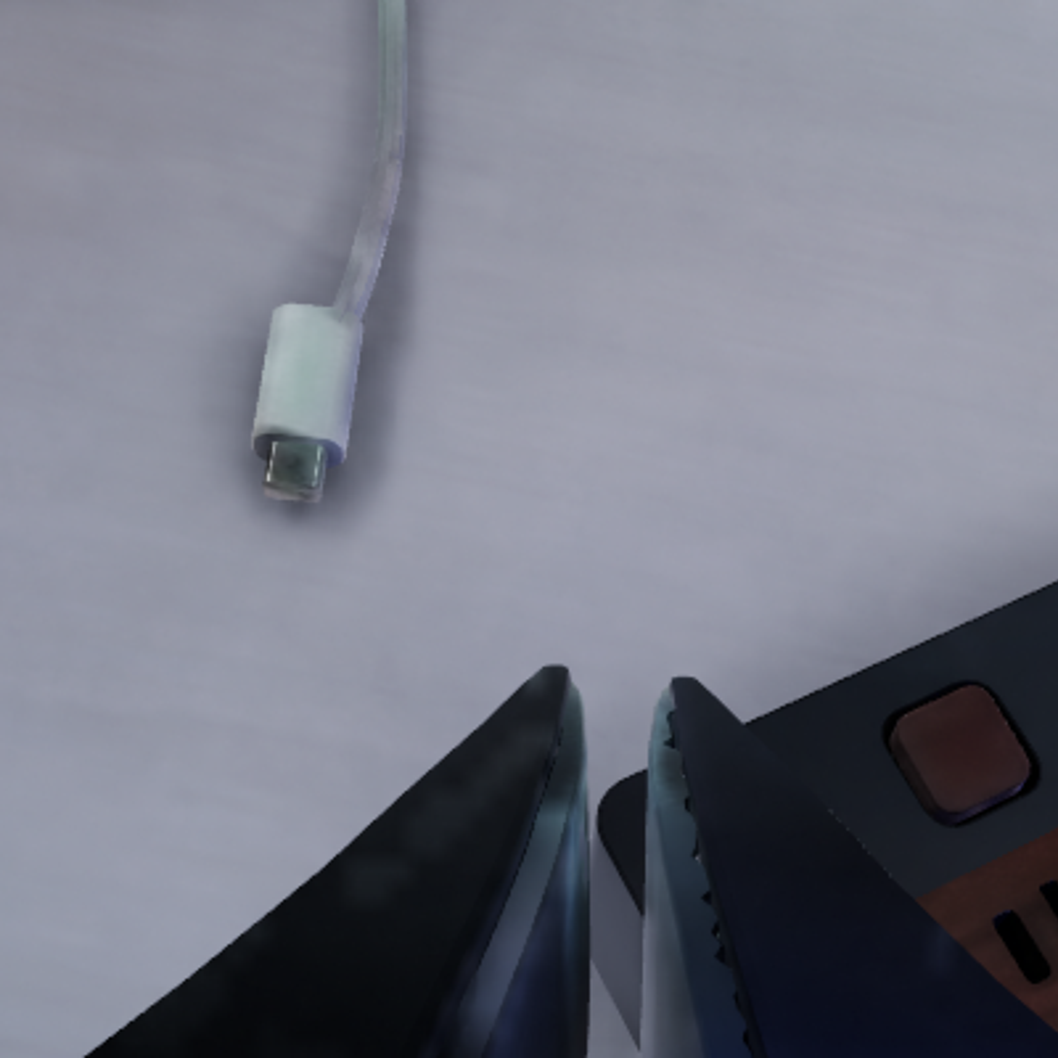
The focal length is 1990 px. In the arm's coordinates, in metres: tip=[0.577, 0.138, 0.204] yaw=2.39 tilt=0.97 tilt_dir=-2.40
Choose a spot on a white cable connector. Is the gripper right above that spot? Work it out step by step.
White cable connector: at (302, 334)
Spot straight below the gripper: below the image
Gap right in the image: about -0.030 m
Gap up in the image: about 0.107 m
Image right, in the arm's axes = (cos(yaw), sin(yaw)) = (cos(2.39), sin(2.39)) = (-0.731, 0.683)
Image up, in the arm's axes = (-sin(yaw), cos(yaw)) = (-0.683, -0.731)
Move = gap right * image right + gap up * image up = -0.030 * (-0.731, 0.683) + 0.107 * (-0.683, -0.731) = (-0.051, -0.099) m
Goal = tip + move = (0.577, 0.138) + (-0.051, -0.099) = (0.526, 0.039) m
Length of the move = sqrt((-0.051)^2 + (-0.099)^2) = 0.111 m
Lined up (within 0.02 m)? 0.111 >= 0.02, so no
